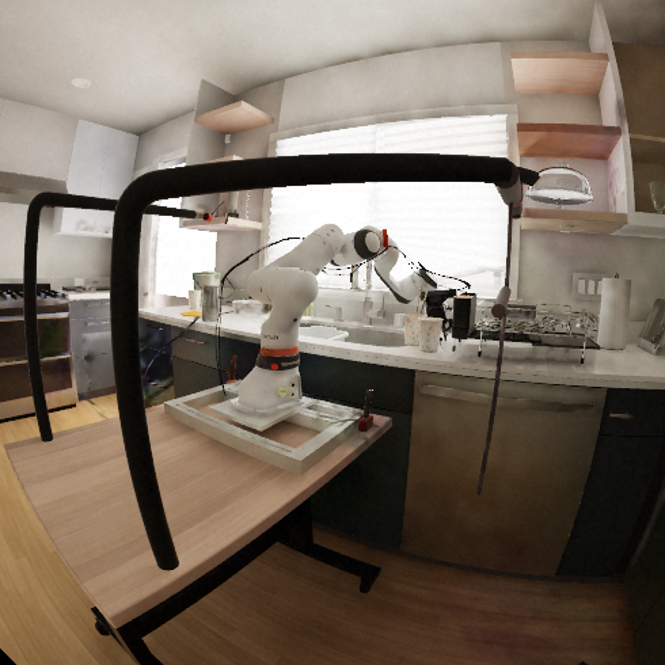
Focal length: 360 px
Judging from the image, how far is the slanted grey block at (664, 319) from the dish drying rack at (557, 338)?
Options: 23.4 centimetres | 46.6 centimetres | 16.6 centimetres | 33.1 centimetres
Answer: 46.6 centimetres
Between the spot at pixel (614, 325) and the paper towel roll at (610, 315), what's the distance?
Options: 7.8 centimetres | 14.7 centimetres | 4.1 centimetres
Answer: 4.1 centimetres
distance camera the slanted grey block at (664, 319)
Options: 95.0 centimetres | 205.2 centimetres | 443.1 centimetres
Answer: 95.0 centimetres
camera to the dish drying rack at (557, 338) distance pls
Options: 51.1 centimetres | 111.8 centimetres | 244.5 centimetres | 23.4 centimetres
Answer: 111.8 centimetres
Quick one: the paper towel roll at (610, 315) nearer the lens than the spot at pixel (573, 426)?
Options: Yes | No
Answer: No
